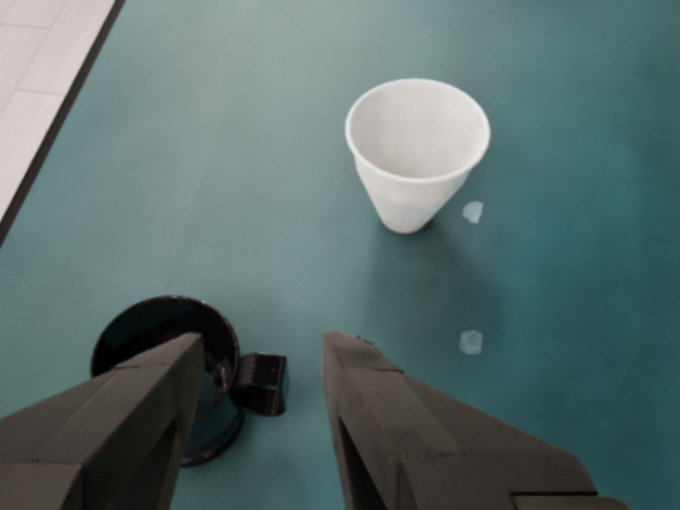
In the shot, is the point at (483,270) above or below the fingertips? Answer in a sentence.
In the shot, the point at (483,270) is above the fingertips.
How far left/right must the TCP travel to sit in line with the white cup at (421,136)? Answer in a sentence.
Lining my fingers up with the white cup at (421,136) takes a sideways move of 3.7 in right.
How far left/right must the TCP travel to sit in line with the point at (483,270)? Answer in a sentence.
Lining my fingers up with the point at (483,270) takes a sideways move of 5.2 in right.
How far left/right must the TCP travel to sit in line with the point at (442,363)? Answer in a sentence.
Lining my fingers up with the point at (442,363) takes a sideways move of 3.9 in right.
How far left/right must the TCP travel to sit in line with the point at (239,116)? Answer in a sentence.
Lining my fingers up with the point at (239,116) takes a sideways move of 1.0 in left.
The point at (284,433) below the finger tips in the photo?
Yes.
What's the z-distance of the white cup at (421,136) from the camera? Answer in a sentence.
Seen from the camera, the white cup at (421,136) lies at a depth of 17.1 in.
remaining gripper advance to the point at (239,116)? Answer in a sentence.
The point at (239,116) lies ahead of the gripper tips, along the gripper axis, by 14.9 in.
